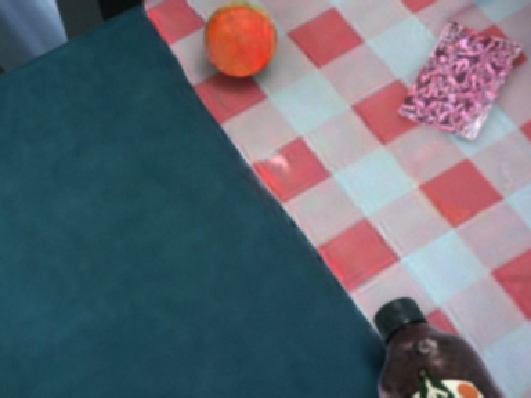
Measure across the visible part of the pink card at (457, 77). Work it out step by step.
True size ≈ 5.7 cm
Endpoints: (426, 61), (496, 97)
Apparent size = √((496 − 426)² + (97 − 61)²) = 79 px
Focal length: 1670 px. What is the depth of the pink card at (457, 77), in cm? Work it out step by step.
Distance = focal length × true size / apparent size = 1670 × 5.7 / 79 = 120.5 cm
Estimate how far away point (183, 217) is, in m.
1.116
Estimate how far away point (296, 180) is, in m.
1.121
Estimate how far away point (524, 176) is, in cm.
110.1
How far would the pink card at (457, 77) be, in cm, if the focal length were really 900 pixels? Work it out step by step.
Distance = focal length × true size / apparent size = 900 × 5.7 / 79 = 64.9 cm
